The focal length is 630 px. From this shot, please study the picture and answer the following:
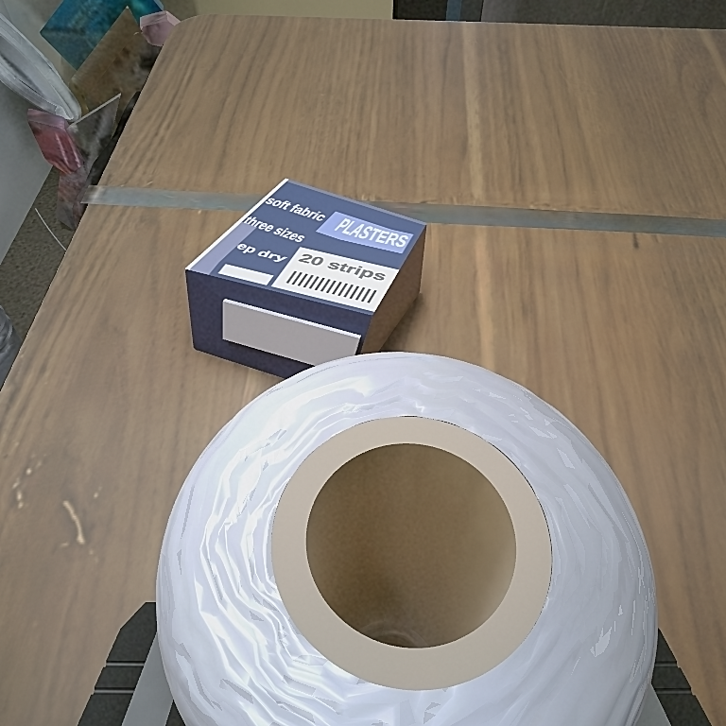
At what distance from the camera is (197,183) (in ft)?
1.199

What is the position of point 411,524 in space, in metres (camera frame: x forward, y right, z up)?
(0.080, 0.006, -0.020)

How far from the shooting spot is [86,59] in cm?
142.6

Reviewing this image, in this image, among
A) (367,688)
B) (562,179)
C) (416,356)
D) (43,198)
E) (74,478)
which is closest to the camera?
(367,688)

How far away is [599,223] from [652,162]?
69 mm

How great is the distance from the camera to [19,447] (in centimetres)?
26.5

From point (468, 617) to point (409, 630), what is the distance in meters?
0.042

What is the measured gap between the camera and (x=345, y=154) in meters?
0.381

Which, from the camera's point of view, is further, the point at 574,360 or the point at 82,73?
the point at 82,73

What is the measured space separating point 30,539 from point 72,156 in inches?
54.11

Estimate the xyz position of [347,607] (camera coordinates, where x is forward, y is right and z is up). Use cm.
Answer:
(10.2, -0.3, -4.0)

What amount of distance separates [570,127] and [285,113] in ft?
0.594

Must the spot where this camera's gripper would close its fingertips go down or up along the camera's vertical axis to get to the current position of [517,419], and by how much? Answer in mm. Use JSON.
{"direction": "up", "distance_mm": 35}

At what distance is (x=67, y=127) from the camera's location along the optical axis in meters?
1.396

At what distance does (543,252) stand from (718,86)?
214 mm

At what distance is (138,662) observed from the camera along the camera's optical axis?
85mm

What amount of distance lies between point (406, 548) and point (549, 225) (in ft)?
0.958

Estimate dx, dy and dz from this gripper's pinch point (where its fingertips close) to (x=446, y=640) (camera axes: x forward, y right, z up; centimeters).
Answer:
(0.3, 1.0, -0.3)

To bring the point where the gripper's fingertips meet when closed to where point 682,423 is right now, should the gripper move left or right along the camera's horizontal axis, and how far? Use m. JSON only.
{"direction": "right", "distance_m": 0.134}

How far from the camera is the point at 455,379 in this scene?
0.068m

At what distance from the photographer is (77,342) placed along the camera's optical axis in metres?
0.297

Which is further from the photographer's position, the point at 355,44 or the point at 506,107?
the point at 355,44

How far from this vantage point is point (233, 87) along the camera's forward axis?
0.424m

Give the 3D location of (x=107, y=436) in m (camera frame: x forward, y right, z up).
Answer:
(0.268, -0.109, -0.031)

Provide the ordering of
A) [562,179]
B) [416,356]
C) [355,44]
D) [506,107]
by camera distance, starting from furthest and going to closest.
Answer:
[355,44] → [506,107] → [562,179] → [416,356]

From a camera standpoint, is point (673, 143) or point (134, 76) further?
point (134, 76)

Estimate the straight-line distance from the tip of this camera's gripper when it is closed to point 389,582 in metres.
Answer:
0.007
